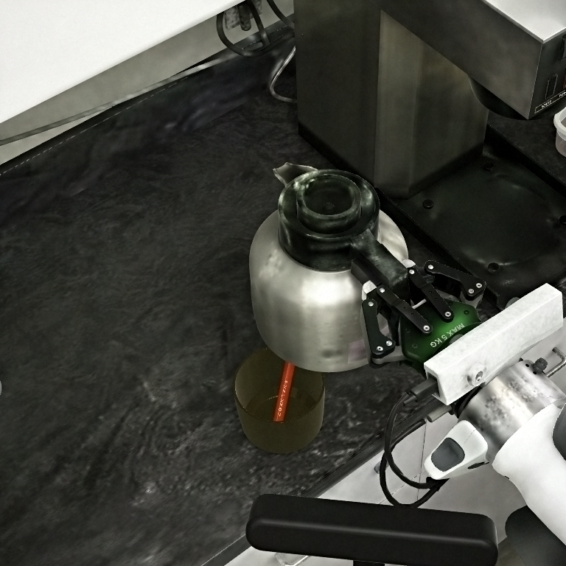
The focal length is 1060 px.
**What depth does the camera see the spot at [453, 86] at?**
4.6ft

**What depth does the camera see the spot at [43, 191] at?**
5.0ft

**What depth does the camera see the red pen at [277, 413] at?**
4.2ft

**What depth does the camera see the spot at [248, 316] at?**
4.6ft

